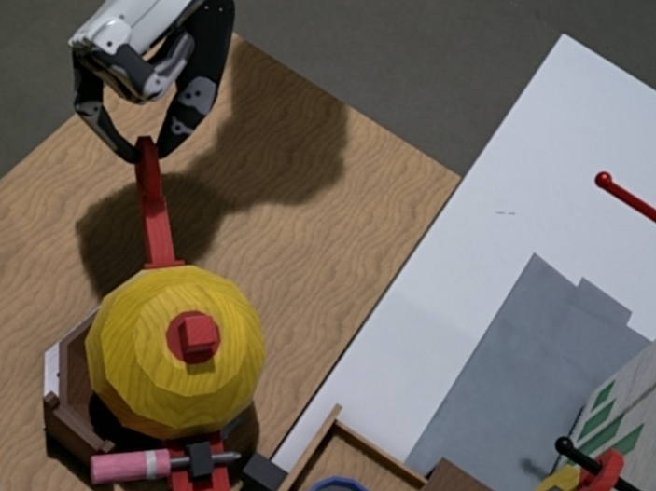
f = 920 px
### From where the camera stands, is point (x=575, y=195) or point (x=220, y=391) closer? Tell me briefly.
point (x=220, y=391)

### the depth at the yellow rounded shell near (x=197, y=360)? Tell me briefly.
Around 508 millimeters.

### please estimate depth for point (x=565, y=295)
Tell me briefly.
Depth: 734 millimeters.

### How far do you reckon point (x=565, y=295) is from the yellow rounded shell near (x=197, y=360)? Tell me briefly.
I get 347 millimeters.

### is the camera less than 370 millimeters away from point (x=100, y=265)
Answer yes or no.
no

